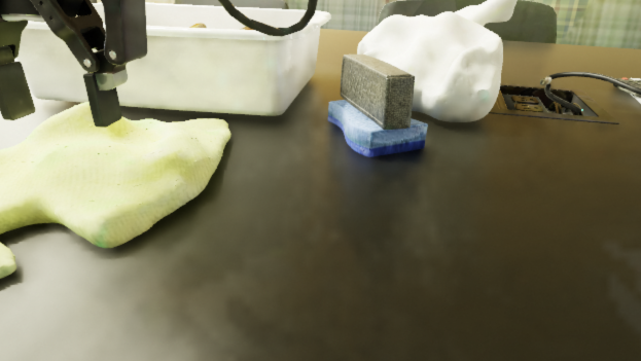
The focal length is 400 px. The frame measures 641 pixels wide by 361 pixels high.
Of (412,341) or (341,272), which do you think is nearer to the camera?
(412,341)

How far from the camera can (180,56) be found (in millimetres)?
438

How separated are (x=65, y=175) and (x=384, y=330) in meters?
0.236

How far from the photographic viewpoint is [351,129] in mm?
397

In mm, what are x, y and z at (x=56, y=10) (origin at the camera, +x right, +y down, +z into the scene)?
(-156, -100, 242)

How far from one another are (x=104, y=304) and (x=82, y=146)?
15.1 centimetres

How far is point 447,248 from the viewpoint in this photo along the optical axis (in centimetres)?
26.0

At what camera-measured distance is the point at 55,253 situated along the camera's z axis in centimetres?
25.6

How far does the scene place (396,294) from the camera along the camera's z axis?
0.733ft

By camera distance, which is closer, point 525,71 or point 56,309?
point 56,309

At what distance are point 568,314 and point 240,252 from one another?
0.190 meters

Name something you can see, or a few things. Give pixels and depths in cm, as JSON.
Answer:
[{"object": "blue sponge", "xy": [389, 141], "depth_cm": 38.3}, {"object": "yellow-green cloth", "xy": [93, 165], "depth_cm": 29.3}, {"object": "white plastic bag", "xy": [444, 49], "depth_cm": 47.2}, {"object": "dark grey block", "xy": [367, 86], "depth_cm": 39.5}]

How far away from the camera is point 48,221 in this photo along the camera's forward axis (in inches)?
10.99

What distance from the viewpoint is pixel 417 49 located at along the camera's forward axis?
0.470 meters

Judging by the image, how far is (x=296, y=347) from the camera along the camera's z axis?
0.636 feet

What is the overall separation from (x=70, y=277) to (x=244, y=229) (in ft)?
0.329

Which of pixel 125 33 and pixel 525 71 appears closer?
pixel 125 33

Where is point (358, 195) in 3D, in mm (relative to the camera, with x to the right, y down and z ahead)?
(31, 12, 319)
